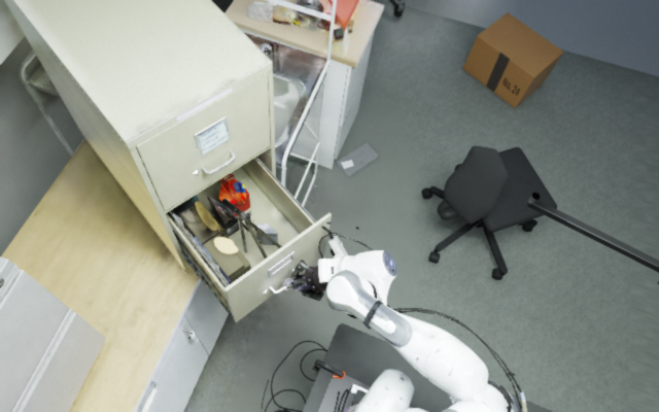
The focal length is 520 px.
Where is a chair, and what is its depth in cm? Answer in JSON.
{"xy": [469, 195], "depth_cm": 238.8}
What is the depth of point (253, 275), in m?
1.349
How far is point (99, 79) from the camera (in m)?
1.143
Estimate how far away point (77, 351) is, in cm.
143.1
